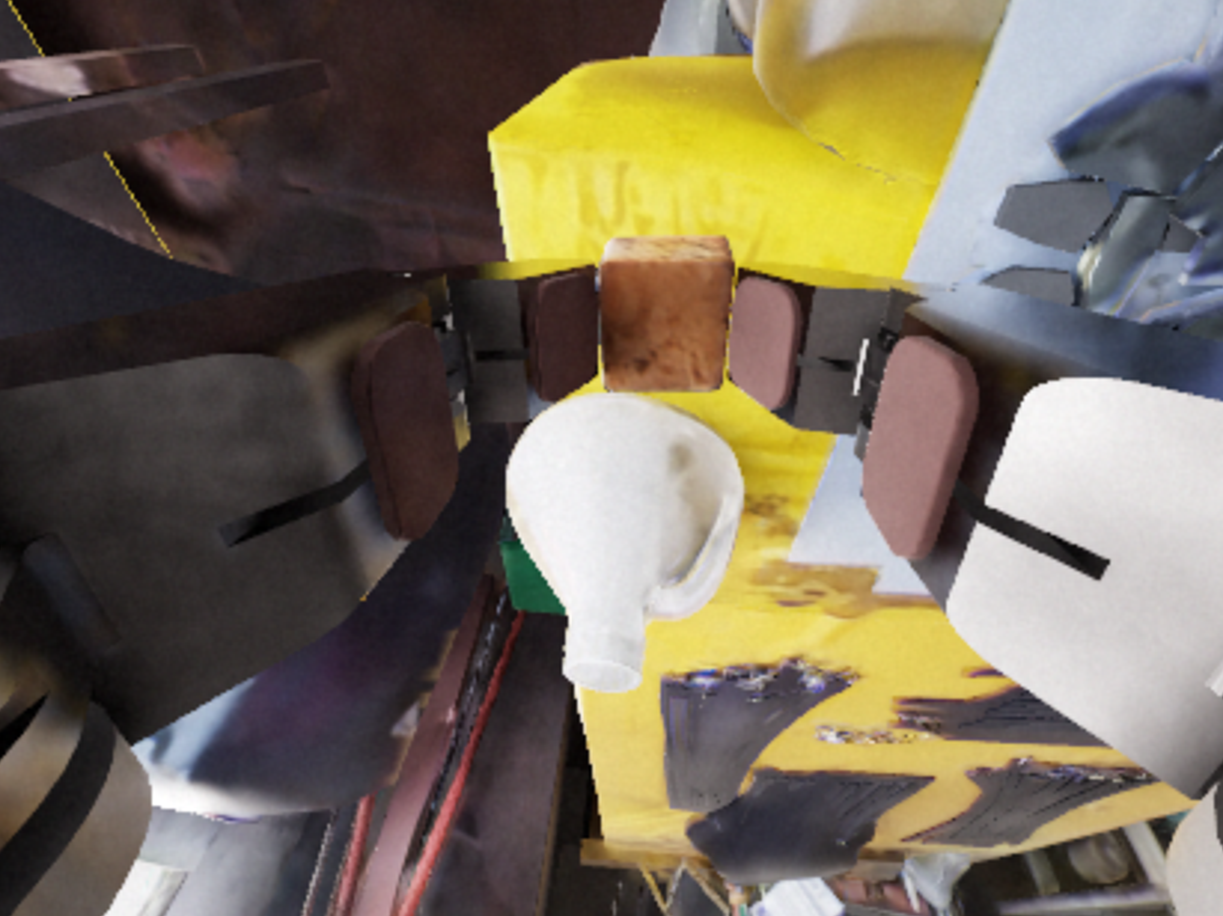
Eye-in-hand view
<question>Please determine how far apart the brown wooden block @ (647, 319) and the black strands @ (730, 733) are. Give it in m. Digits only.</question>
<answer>0.739</answer>
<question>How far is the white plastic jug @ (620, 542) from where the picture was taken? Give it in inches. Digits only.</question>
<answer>10.6</answer>
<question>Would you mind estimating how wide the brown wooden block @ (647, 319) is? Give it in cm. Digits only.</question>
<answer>3.7</answer>
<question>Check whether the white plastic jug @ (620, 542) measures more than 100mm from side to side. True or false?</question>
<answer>True.</answer>
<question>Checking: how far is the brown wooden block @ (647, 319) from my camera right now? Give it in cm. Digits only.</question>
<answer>13.7</answer>
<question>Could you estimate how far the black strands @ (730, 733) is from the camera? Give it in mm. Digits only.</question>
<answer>690</answer>
